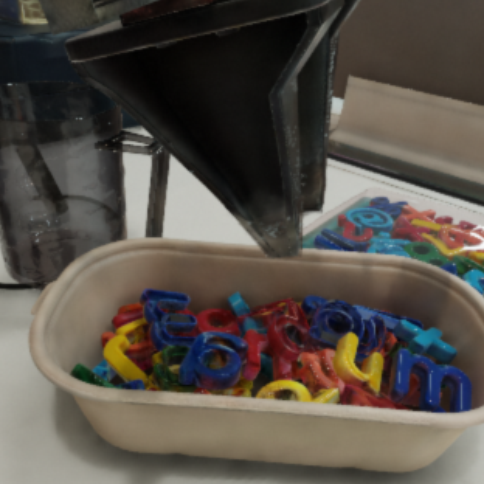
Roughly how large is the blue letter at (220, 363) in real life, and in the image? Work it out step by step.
Actual size ≈ 2.2 cm
Edge pixels: (187, 353), (240, 369)
Size in the image = √((240 - 187)² + (369 - 353)²) = 55 px
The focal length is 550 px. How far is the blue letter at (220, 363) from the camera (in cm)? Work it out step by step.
Depth = focal length × actual size / size in the image = 550 × 2.2 / 55 = 22.0 cm
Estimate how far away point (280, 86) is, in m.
0.126
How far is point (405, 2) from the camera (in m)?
0.542
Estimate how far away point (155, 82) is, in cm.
15.0
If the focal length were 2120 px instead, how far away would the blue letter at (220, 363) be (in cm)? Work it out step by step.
Depth = focal length × actual size / size in the image = 2120 × 2.2 / 55 = 84.8 cm
